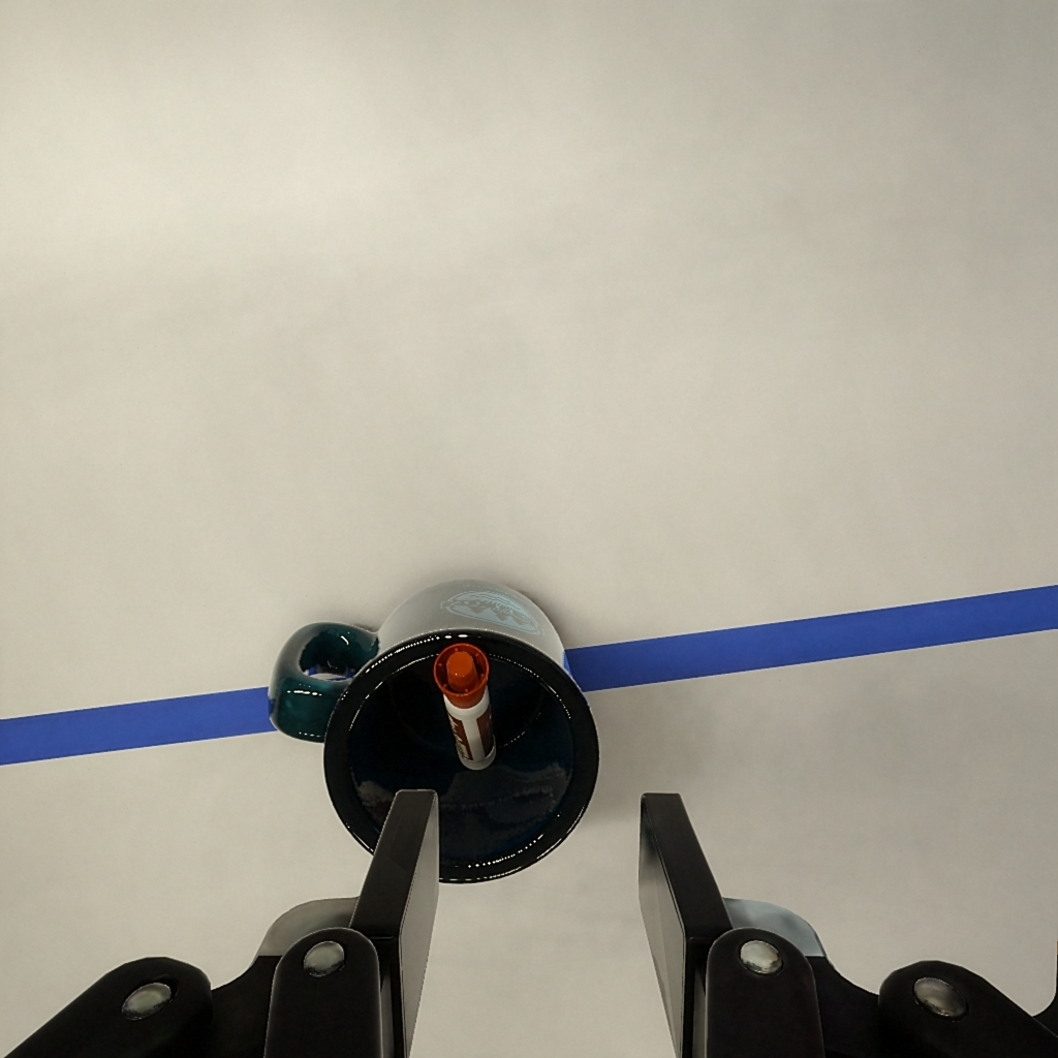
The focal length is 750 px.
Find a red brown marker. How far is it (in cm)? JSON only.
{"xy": [475, 750], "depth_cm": 32.5}
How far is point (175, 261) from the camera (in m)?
0.326
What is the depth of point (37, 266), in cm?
32.3
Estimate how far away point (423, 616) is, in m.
0.307
